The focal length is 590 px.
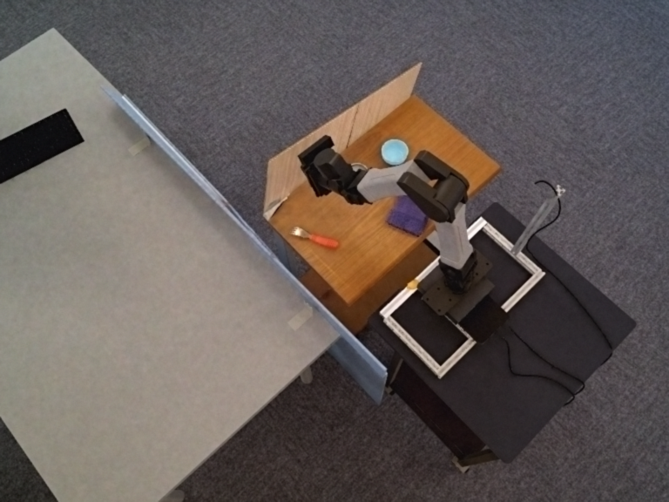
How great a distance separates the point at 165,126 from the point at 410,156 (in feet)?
4.390

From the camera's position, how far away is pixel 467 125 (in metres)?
2.584

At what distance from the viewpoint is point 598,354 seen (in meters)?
1.528

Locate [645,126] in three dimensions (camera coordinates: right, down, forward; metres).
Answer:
(1.343, -0.537, 2.569)

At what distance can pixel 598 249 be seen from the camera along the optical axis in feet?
7.732

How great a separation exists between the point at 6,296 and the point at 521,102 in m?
2.141

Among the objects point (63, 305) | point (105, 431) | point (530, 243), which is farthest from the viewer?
point (530, 243)

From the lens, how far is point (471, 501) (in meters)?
2.017

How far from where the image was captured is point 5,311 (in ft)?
5.027

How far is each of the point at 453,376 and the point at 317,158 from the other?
0.647 m

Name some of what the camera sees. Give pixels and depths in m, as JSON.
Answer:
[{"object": "light blue bowl", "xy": [397, 154], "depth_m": 1.710}, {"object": "red fork", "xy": [304, 234], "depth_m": 1.612}]

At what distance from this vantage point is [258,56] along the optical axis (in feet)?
8.987

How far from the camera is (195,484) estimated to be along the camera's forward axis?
204.9 centimetres

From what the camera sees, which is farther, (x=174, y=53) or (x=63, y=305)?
(x=174, y=53)

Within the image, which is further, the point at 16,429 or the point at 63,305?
the point at 63,305

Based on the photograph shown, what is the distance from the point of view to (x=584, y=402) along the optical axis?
213.6 cm

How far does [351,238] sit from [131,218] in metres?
0.607

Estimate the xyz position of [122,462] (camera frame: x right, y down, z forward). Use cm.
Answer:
(-49.7, 49.4, 139.0)
